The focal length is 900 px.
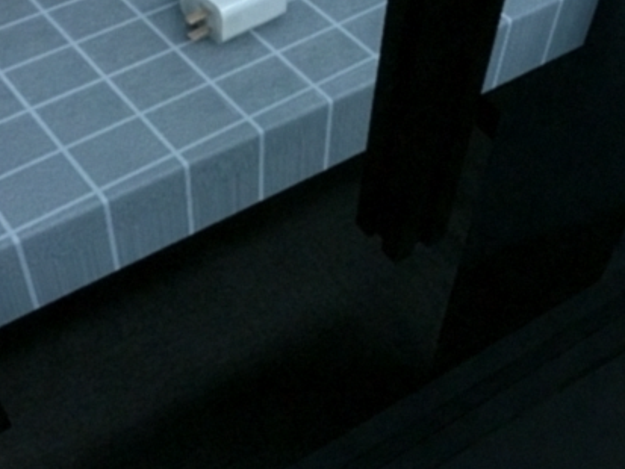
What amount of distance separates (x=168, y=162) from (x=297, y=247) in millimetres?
908

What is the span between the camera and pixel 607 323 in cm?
41.9

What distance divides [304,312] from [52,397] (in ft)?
1.19

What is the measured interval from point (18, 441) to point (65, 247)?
2.554 ft

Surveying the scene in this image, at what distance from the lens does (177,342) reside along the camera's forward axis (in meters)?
1.26

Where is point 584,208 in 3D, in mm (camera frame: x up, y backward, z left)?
(22, -733, -219)

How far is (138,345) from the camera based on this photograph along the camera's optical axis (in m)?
1.26

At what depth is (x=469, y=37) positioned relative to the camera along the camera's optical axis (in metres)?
0.34

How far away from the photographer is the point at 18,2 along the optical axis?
1.833 feet

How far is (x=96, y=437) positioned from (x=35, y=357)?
0.15m

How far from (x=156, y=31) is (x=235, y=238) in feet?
2.79

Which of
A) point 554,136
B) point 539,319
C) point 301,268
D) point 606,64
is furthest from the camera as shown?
point 301,268

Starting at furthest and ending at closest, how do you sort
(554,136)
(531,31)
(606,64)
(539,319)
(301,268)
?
(301,268), (554,136), (606,64), (531,31), (539,319)

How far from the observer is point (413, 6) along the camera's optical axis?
13.15 inches

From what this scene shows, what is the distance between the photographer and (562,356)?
40.1 cm

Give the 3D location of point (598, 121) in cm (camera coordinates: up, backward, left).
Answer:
(8.5, -67.7, -21.4)

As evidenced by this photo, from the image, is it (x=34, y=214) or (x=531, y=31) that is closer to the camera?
(x=34, y=214)

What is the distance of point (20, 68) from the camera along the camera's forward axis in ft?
1.70

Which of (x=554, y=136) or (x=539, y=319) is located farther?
(x=554, y=136)

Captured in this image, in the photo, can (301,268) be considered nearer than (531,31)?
No

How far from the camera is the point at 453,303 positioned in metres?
0.97

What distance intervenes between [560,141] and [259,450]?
62.6 cm

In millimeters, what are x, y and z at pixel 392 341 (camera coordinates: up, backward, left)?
(-148, -1284, -112)
